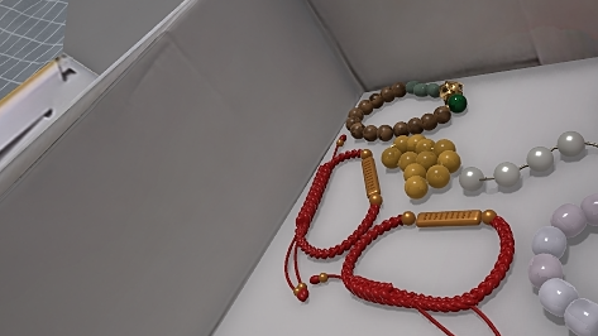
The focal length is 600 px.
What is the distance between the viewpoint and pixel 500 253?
23.3 centimetres

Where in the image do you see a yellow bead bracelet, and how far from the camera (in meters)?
(415,156), 0.294 meters

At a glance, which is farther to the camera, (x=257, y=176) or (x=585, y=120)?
(x=257, y=176)

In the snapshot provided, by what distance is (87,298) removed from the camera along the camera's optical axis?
0.24 metres

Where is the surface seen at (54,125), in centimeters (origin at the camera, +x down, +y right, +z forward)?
(-1.7, -9.8, 25.1)

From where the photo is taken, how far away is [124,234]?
0.853 feet

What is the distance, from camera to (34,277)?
0.760 ft

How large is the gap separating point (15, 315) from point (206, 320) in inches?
3.29

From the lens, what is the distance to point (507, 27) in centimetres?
30.8

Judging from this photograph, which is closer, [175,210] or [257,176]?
[175,210]

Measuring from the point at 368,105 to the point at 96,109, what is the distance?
0.16 meters

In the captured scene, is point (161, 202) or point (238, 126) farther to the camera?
point (238, 126)

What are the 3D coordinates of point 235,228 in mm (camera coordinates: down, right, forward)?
(30, -31, 300)

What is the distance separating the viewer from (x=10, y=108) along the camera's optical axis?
503 mm

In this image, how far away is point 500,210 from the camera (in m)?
0.25

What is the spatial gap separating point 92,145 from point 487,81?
0.21m

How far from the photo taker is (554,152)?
0.852 feet

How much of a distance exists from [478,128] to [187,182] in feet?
0.48

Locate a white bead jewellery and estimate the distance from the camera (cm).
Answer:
[537, 156], 24.9 cm

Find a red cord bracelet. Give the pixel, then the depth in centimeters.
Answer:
(412,301), 23.1 centimeters
